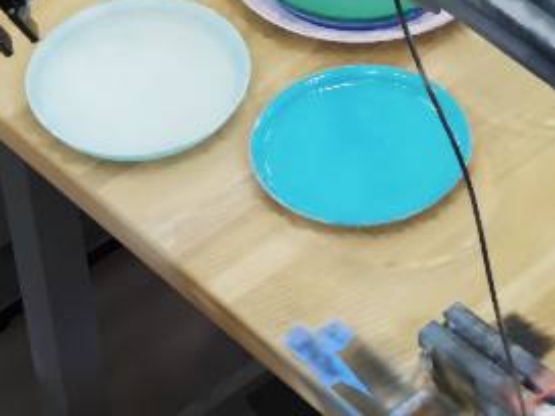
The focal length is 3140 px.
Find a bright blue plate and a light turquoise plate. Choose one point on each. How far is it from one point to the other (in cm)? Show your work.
Bright blue plate: at (390, 158), depth: about 250.7 cm
Light turquoise plate: at (113, 68), depth: about 261.2 cm
Difference in the image plane: about 23.3 cm
Depth difference = 261.2 - 250.7 = 10.5 cm
Straight-line distance = sqrt(difference in the image plane^2 + depth difference^2) = sqrt(23.3^2 + 10.5^2) = 25.6 cm
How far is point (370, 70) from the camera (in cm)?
256.9
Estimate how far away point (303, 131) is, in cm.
253.8
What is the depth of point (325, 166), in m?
2.507
